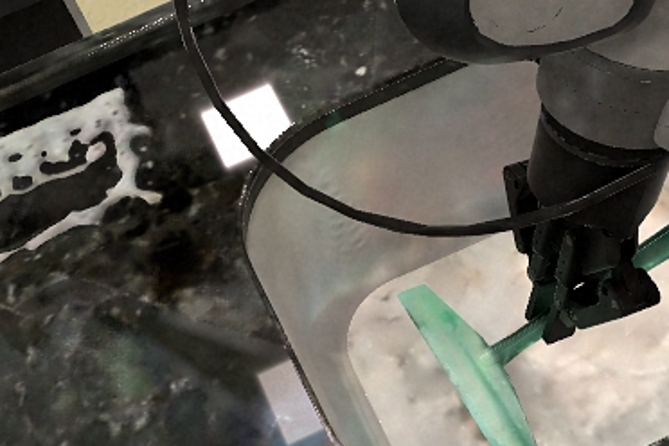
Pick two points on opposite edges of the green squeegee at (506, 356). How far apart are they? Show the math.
Actual span ≈ 6.7 cm
Endpoints: (455, 389), (541, 335)
Span in pixels = √((541 − 455)² + (389 − 335)²) = 102 px
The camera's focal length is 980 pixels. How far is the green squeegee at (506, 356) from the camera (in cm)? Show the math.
Distance = focal length × actual span / span in pixels = 980 × 6.7 / 102 = 64.4 cm
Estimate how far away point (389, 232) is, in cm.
72.8
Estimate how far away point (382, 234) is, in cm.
72.6
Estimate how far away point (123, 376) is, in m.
0.54
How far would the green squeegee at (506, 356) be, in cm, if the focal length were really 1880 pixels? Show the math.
Distance = focal length × actual span / span in pixels = 1880 × 6.7 / 102 = 123.5 cm
